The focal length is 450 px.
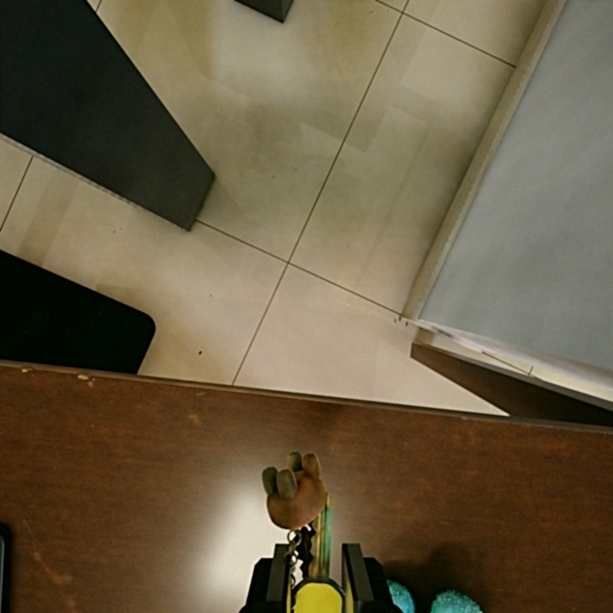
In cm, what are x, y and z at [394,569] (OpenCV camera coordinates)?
(5.3, 15.8, 26.9)

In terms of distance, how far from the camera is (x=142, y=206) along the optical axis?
0.697m

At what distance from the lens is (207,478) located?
0.871 feet

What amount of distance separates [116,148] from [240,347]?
544 millimetres

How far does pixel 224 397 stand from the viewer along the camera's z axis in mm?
264

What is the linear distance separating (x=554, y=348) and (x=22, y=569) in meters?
0.446

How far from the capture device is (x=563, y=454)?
268 mm

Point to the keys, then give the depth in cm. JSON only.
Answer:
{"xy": [291, 494], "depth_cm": 15.2}

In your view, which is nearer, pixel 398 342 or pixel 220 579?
pixel 220 579

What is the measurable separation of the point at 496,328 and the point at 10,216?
1.015 meters

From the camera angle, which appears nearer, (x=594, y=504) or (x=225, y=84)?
(x=594, y=504)

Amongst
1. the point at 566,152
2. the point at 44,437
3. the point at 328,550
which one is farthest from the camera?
the point at 566,152

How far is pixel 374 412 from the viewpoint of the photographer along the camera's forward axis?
265mm

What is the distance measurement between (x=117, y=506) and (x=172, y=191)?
62.5 cm

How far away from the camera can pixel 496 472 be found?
26.8 centimetres

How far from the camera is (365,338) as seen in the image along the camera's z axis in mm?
1007

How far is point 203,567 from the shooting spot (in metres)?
0.267

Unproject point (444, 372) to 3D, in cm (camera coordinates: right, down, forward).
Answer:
(23.6, 11.2, 76.3)
